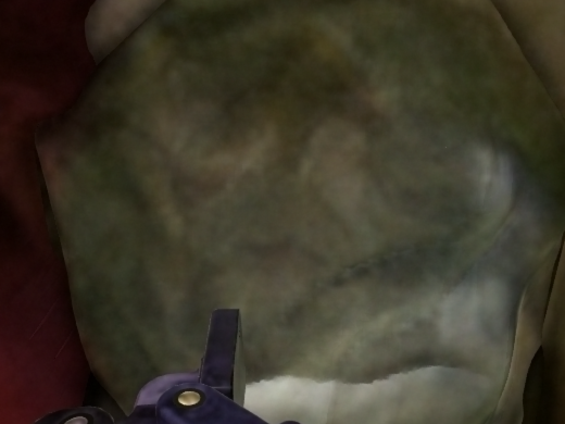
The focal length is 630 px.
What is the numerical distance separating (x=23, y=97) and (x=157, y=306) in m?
0.096

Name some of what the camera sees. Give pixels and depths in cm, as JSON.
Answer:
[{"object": "dark cloth", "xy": [534, 375], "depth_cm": 28.2}]

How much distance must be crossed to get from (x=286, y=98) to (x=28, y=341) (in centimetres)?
14.5

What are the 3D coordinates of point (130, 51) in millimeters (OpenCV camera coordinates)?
(-59, -63, 245)

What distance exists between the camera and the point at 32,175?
0.910 feet

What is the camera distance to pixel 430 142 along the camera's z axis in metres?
0.196

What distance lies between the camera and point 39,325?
26.8 cm

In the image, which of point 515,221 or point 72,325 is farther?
point 72,325

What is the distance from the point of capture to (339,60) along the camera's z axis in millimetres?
212

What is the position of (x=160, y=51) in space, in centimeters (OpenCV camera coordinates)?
(-4.6, -6.0, 23.6)

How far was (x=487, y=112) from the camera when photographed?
0.699 feet

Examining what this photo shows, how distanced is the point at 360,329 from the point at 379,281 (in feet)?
0.062

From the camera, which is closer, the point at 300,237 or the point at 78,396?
the point at 300,237

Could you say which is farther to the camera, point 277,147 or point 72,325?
point 72,325

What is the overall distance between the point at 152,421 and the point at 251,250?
0.129 meters

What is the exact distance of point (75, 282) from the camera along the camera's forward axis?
0.277 m

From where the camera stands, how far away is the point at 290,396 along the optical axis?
8.85 inches

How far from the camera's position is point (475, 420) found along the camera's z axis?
0.226 meters
